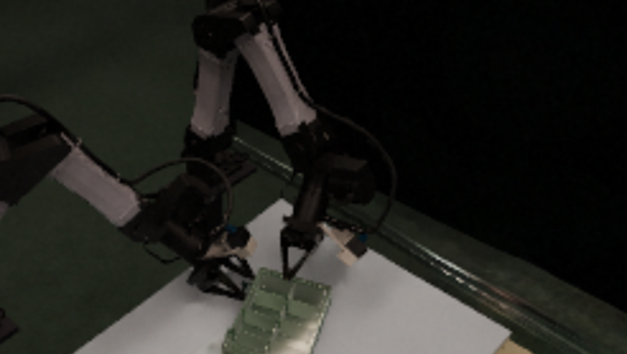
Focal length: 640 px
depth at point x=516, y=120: 1.89 m
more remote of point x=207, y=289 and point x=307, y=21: point x=307, y=21
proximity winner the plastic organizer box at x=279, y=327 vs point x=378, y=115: the plastic organizer box at x=279, y=327
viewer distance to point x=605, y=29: 1.64 m
